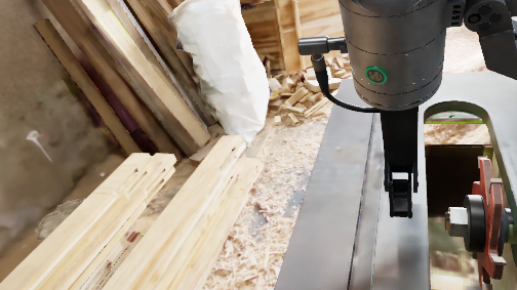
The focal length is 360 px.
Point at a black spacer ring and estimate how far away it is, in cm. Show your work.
Position in the image: (475, 241)
Endpoints: (473, 194), (475, 252)
Span in pixels = sqrt((475 - 473)**2 + (252 - 194)**2) = 58 px
True span ~ 6.6 cm
Distance from the camera = focal length * true span / span in pixels = 360 * 6.6 / 58 = 41.0 cm
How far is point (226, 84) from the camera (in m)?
2.23
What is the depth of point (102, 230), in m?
1.41
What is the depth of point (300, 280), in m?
0.35
